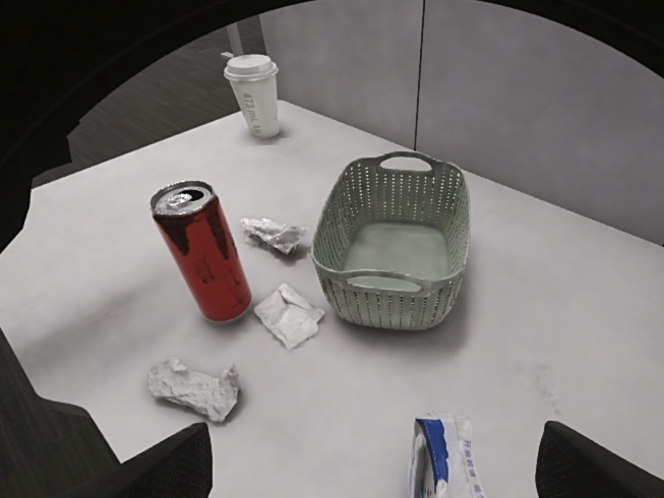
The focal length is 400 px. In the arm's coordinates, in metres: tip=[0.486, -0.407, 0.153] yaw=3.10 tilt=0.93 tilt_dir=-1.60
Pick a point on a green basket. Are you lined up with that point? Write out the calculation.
Green basket: pixel (390, 275)
Where the gripper would land if lowered vertically: below the image
Offset right in the image ≈ 0.007 m
Offset up in the image ≈ 0.191 m
Image right, in the arm's axes = (cos(yaw), sin(yaw)) = (cos(3.10), sin(3.10)) = (-0.999, 0.042)
Image up, in the arm's axes = (-sin(yaw), cos(yaw)) = (-0.042, -0.999)
Move = offset right · image right + offset up · image up = 0.007 · (-0.999, 0.042) + 0.191 · (-0.042, -0.999) = (-0.015, -0.191) m
New position = tip + move = (0.486, -0.407) + (-0.015, -0.191) = (0.471, -0.598) m
Distance to move = √((-0.015)² + (-0.191)²) = 0.192 m
Lined up (within 0.02 m)? 0.192 ≥ 0.02, so no
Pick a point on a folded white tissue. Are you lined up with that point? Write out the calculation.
Folded white tissue: pixel (283, 318)
Where the gripper would land if lowered vertically: below the image
Offset right in the image ≈ -0.106 m
Offset up in the image ≈ 0.218 m
Image right, in the arm's axes = (cos(yaw), sin(yaw)) = (cos(3.10), sin(3.10)) = (-0.999, 0.042)
Image up, in the arm's axes = (-sin(yaw), cos(yaw)) = (-0.042, -0.999)
Move = offset right · image right + offset up · image up = -0.106 · (-0.999, 0.042) + 0.218 · (-0.042, -0.999) = (0.097, -0.222) m
New position = tip + move = (0.486, -0.407) + (0.097, -0.222) = (0.583, -0.629) m
Distance to move = √(0.097² + (-0.222)²) = 0.242 m
Lined up (within 0.02 m)? 0.242 ≥ 0.02, so no
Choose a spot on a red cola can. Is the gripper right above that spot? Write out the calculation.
Red cola can: pixel (227, 290)
Where the gripper would land if lowered vertically: below the image
Offset right in the image ≈ -0.156 m
Offset up in the image ≈ 0.222 m
Image right, in the arm's axes = (cos(yaw), sin(yaw)) = (cos(3.10), sin(3.10)) = (-0.999, 0.042)
Image up, in the arm's axes = (-sin(yaw), cos(yaw)) = (-0.042, -0.999)
Move = offset right · image right + offset up · image up = -0.156 · (-0.999, 0.042) + 0.222 · (-0.042, -0.999) = (0.147, -0.228) m
New position = tip + move = (0.486, -0.407) + (0.147, -0.228) = (0.633, -0.635) m
Distance to move = √(0.147² + (-0.228)²) = 0.271 m
Lined up (within 0.02 m)? 0.271 ≥ 0.02, so no
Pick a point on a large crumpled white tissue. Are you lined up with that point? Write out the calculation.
Large crumpled white tissue: pixel (205, 399)
Where the gripper would land if lowered vertically: below the image
Offset right in the image ≈ -0.156 m
Offset up in the image ≈ 0.123 m
Image right, in the arm's axes = (cos(yaw), sin(yaw)) = (cos(3.10), sin(3.10)) = (-0.999, 0.042)
Image up, in the arm's axes = (-sin(yaw), cos(yaw)) = (-0.042, -0.999)
Move = offset right · image right + offset up · image up = -0.156 · (-0.999, 0.042) + 0.123 · (-0.042, -0.999) = (0.151, -0.129) m
New position = tip + move = (0.486, -0.407) + (0.151, -0.129) = (0.637, -0.536) m
Distance to move = √(0.151² + (-0.129)²) = 0.199 m
Lined up (within 0.02 m)? 0.199 ≥ 0.02, so no
